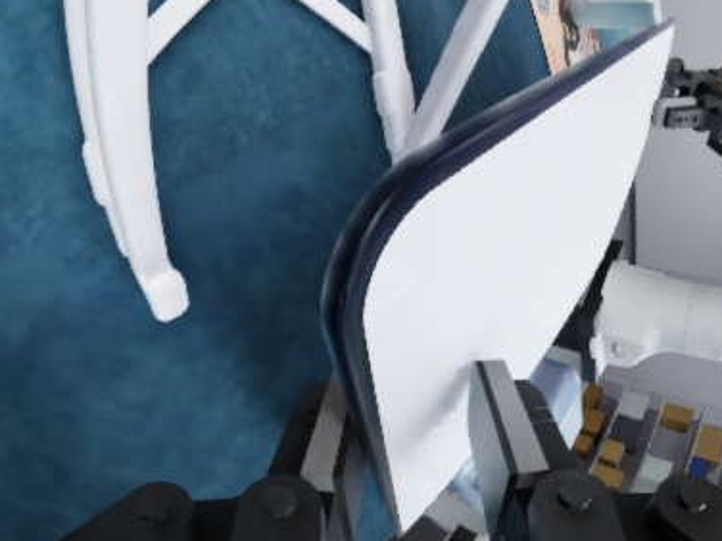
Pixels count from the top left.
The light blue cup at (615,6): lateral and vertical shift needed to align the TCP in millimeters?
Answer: right 223 / up 212
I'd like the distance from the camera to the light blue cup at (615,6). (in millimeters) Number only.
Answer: 342
